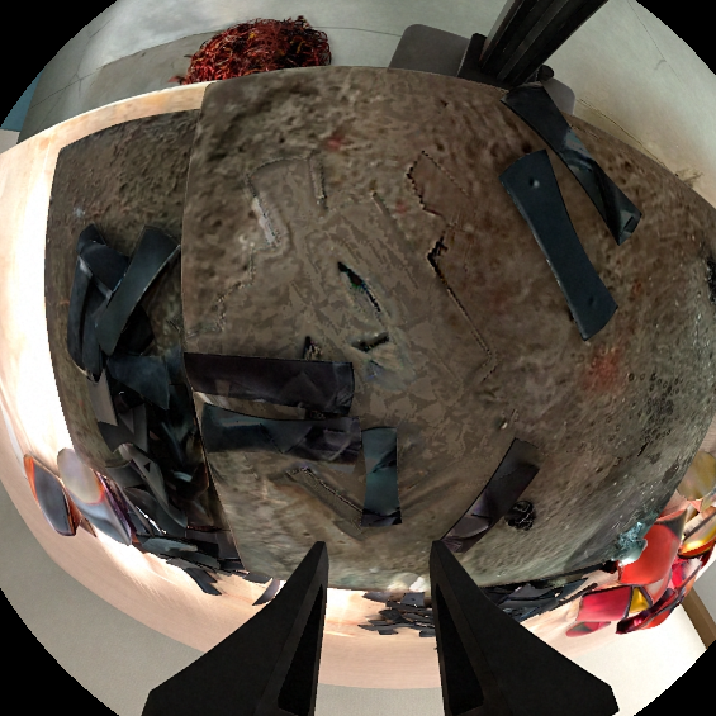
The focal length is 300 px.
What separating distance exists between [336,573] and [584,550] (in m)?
0.148

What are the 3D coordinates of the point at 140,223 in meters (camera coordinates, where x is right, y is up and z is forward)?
(-0.092, 0.056, 0.096)

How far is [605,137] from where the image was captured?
0.058m

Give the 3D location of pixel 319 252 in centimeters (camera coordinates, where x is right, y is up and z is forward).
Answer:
(-1.1, 2.9, 8.1)

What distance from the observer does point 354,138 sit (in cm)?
6.9

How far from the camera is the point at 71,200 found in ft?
0.303

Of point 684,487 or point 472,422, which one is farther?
point 684,487

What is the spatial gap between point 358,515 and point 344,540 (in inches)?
0.78

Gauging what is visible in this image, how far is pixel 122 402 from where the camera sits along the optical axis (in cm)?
11.3

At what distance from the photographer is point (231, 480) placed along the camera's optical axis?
0.112 m

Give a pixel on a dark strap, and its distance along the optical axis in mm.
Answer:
(377, 496), 106 mm

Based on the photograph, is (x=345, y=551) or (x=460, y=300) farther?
(x=345, y=551)

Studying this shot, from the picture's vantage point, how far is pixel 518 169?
65 millimetres

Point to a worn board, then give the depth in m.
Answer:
[375,240], 0.079 m

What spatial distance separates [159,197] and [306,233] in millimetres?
74

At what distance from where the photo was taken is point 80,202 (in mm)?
93

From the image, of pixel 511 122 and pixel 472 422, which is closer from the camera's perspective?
pixel 511 122

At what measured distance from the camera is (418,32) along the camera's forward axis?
0.405m
